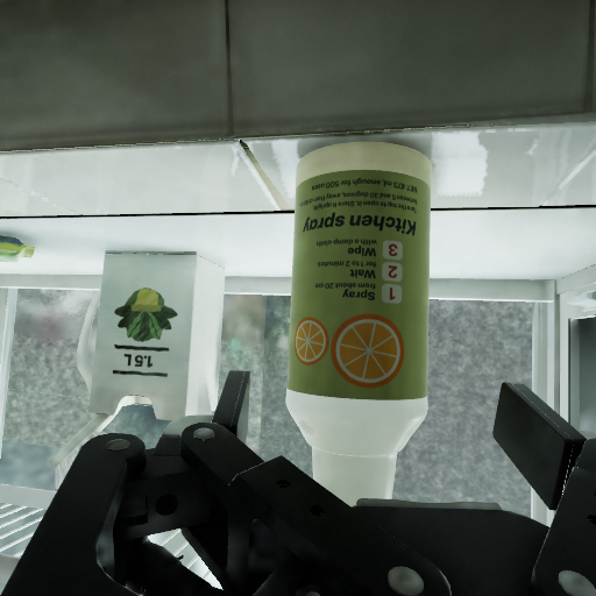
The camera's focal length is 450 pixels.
Tell me how far into the scene the green packet seen at (11, 247) sits, measured from the camera. Report lengths in mm.
Answer:
431 millimetres
how far away is the white jug seen at (154, 316) from the camera in this shot
Report lengths in mm.
Answer:
475 millimetres
pixel (433, 4) further from lens than pixel (369, 512)
Reply YES or NO.
Answer:
YES
What's the distance to the kitchen spray bottle seen at (338, 317) from the camera position? Report lengths in mm.
Answer:
193 millimetres
Kindly provide the distance between the kitchen spray bottle seen at (338, 317) and the white jug seen at (154, 316). Report lengths in mm.
Answer:
329 millimetres
Less than 170 millimetres from the camera: is that where pixel (298, 563) is? Reply YES or NO.
Answer:
YES
How far is pixel (15, 569) away from the green packet seen at (11, 247)? Report lengths in mm.
Answer:
441 millimetres
